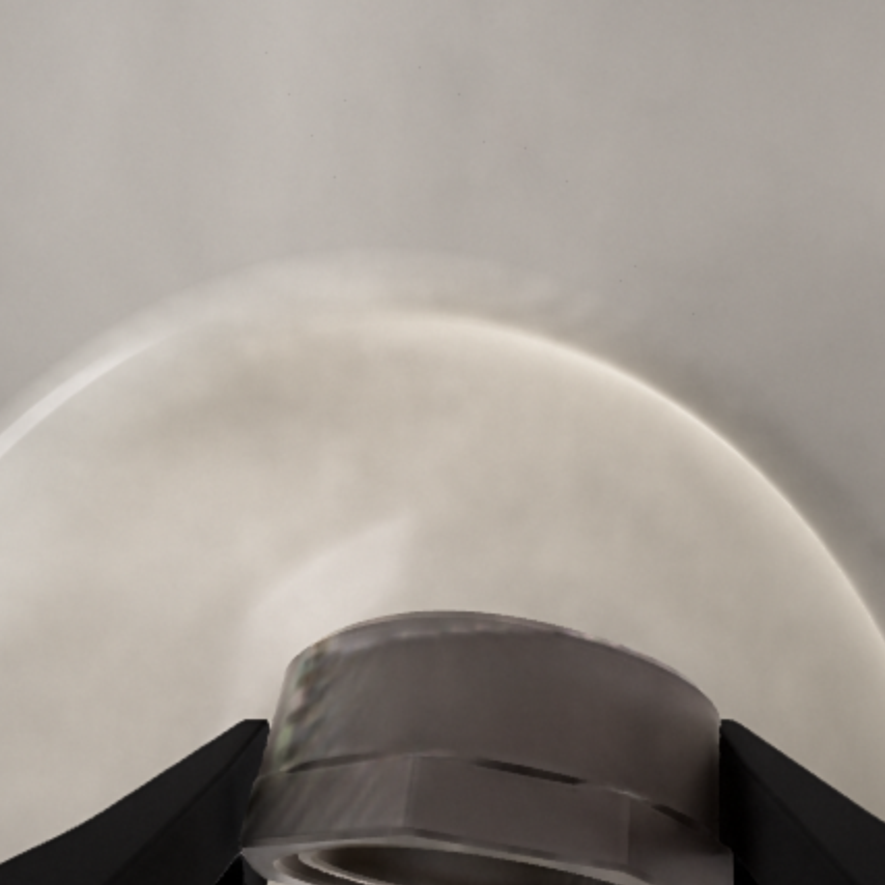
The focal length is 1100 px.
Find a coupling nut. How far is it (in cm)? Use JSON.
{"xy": [541, 730], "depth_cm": 9.6}
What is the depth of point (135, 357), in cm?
18.3
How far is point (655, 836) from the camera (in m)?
0.096
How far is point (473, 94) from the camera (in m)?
0.167
